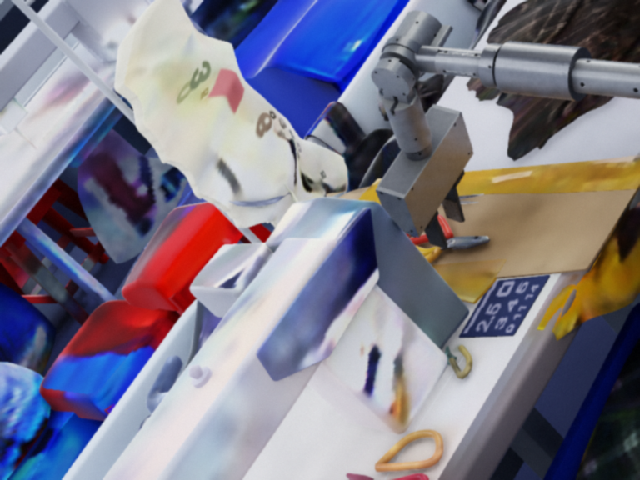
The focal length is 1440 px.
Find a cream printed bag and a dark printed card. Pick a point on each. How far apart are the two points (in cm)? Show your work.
Cream printed bag: pixel (157, 71), depth ≈ 193.4 cm
Dark printed card: pixel (507, 315), depth ≈ 177.4 cm
Gap across the image ≈ 55.4 cm
Depth gap = 193.4 - 177.4 = 16.0 cm
Straight-line distance = √(gap across the image² + depth gap²) = √(55.4² + 16.0²) = 57.7 cm
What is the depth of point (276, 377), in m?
1.637
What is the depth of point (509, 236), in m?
1.892
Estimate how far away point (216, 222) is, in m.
3.438
